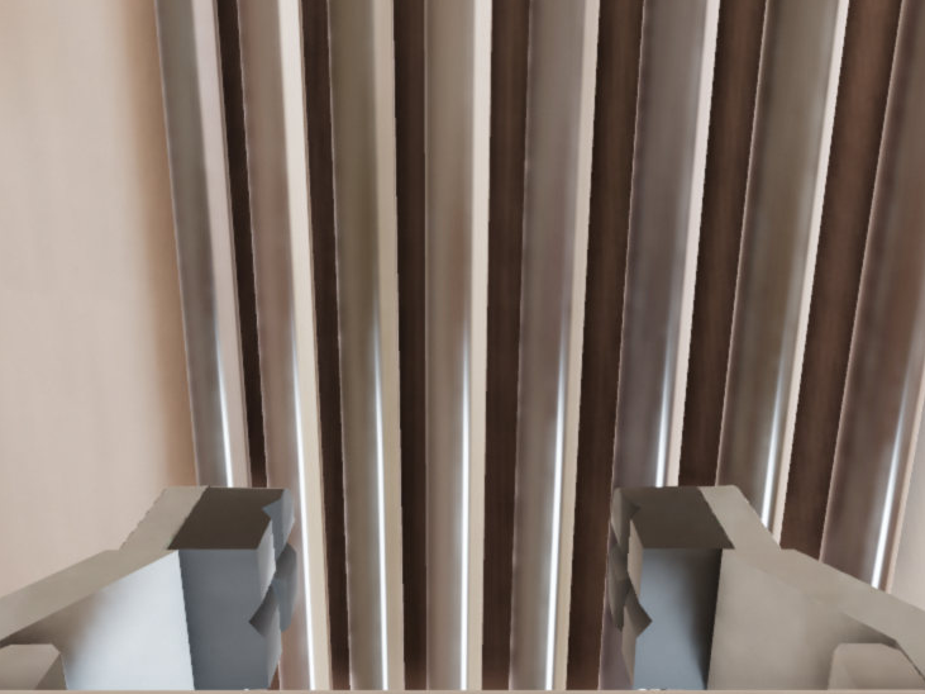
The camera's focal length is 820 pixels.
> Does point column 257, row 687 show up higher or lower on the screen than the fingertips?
Lower.
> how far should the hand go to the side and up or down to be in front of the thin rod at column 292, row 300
Left by 0.027 m, up by 0.021 m.
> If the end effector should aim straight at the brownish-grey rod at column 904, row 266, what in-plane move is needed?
Right by 0.057 m, up by 0.033 m.
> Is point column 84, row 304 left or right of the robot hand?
Left.
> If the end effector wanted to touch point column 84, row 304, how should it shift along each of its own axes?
Left by 0.074 m, up by 0.013 m, forward by 0.065 m.
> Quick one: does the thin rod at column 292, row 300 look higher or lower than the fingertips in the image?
Higher.
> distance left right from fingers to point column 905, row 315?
Right by 0.058 m.
